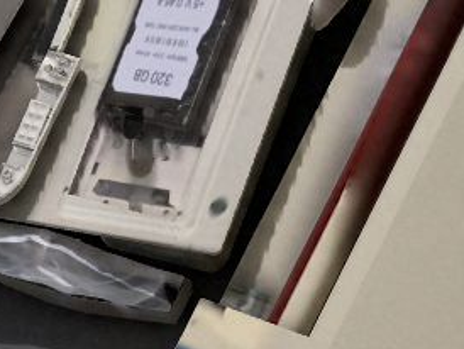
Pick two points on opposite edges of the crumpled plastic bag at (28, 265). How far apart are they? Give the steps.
Physical span: about 3.8 cm
Opposite edges: (20, 291), (42, 228)
Apparent span = sqrt((42 - 20)^2 + (291 - 228)^2) = 67 px
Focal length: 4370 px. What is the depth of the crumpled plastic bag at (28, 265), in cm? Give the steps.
Distance = focal length * physical span / apparent span = 4370 * 3.8 / 67 = 247.9 cm
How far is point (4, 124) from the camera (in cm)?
250.6
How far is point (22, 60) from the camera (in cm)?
251.7
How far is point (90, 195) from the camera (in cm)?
247.5
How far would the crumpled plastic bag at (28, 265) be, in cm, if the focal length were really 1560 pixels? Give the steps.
Distance = focal length * physical span / apparent span = 1560 * 3.8 / 67 = 88.5 cm
